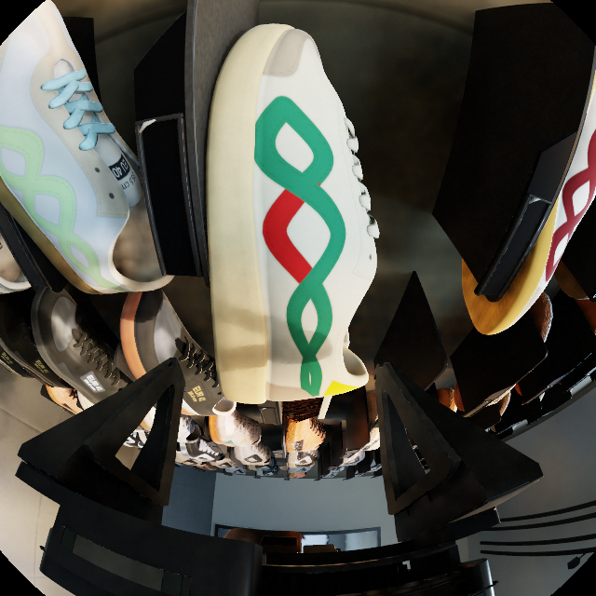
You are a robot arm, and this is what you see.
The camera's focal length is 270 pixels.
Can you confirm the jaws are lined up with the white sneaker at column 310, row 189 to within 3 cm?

No.

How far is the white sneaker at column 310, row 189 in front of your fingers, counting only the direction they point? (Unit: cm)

3.6

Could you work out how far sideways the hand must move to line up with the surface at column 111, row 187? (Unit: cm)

left by 9.6

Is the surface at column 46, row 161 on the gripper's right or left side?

left

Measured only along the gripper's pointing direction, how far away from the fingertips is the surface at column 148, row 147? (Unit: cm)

2.8

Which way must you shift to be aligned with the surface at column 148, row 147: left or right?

left

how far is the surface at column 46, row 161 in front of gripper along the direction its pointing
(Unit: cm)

3.2

